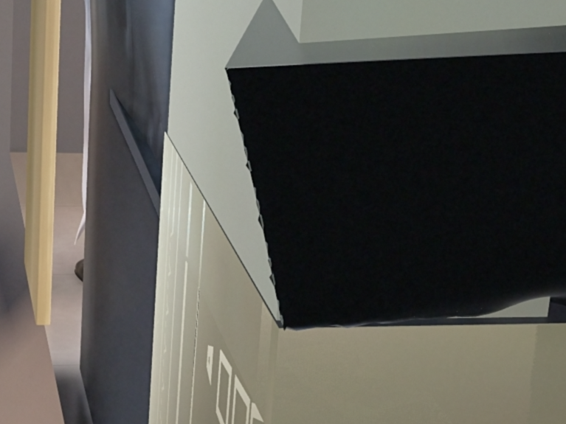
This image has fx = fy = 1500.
depth reading for the surface at (206, 102) ... 173 centimetres
the surface at (229, 231) z distance from camera ... 160 centimetres
the surface at (226, 90) to the surface at (181, 13) straight line ... 32 centimetres
front-most of the surface at (226, 90), the surface at (181, 13) ... The surface at (226, 90)
the surface at (227, 38) observed depth ... 161 centimetres
the surface at (244, 265) distance from lens ... 152 centimetres
the surface at (216, 153) camera range ... 167 centimetres
est. distance the surface at (229, 231) to the surface at (244, 265) ... 8 centimetres
